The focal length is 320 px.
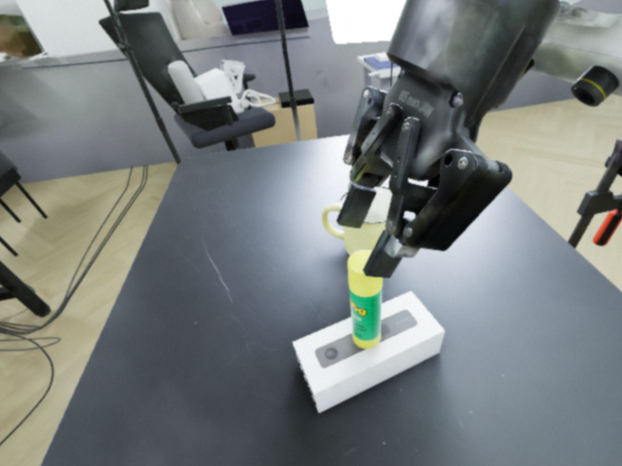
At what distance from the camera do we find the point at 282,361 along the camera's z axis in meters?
0.378

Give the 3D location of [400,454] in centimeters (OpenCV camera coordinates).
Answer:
(8.5, 21.0, 28.3)

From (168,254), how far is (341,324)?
1.160 feet

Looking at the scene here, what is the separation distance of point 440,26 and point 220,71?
1757mm

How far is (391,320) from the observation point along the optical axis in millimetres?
348

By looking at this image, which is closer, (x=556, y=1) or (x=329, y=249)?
(x=556, y=1)

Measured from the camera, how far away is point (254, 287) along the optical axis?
479 millimetres

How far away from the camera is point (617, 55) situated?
0.154 m

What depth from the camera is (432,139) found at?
0.173m

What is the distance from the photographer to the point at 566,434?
0.272m

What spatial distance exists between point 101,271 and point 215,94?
41.68 inches

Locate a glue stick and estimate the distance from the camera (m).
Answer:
[364, 321], 0.295 m

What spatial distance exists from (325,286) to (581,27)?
0.370 metres

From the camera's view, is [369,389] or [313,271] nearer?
[369,389]

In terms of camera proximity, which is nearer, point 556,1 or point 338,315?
point 556,1

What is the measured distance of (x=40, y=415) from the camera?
1143 mm

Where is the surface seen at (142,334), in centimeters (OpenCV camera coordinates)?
(-22.1, 13.6, 44.0)

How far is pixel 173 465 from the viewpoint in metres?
0.309
